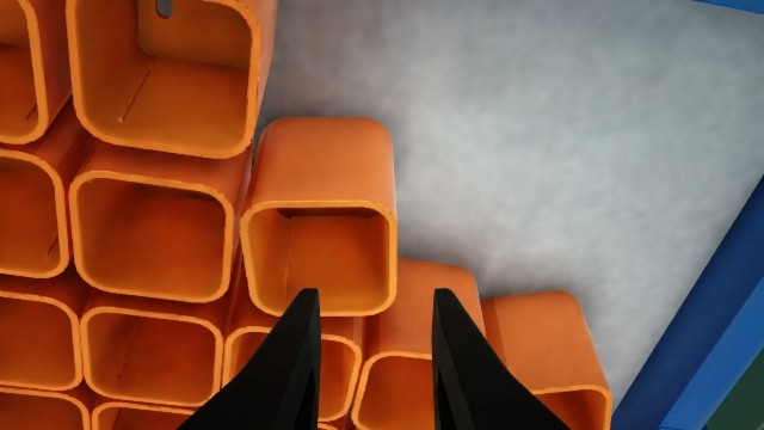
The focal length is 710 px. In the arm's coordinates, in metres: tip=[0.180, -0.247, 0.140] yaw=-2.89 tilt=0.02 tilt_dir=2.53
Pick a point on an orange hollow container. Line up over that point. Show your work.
Orange hollow container: pixel (288, 217)
Spot straight below the gripper: (375, 172)
Gap right in the image ≈ -0.023 m
Gap up in the image ≈ -0.014 m
Image right, in the arm's axes = (cos(yaw), sin(yaw)) = (cos(-2.89), sin(-2.89)) = (-0.969, -0.249)
Image up, in the arm's axes = (-sin(yaw), cos(yaw)) = (0.249, -0.969)
Move = gap right * image right + gap up * image up = -0.023 * (-0.969, -0.249) + (-0.014) * (0.249, -0.969) = (0.019, 0.019) m
New position = tip + move = (0.180, -0.247) + (0.019, 0.019) = (0.199, -0.228) m
Distance to move = sqrt(0.019^2 + 0.019^2) = 0.027 m
Lined up already (within 0.02 m)? 0.027 >= 0.02, so no
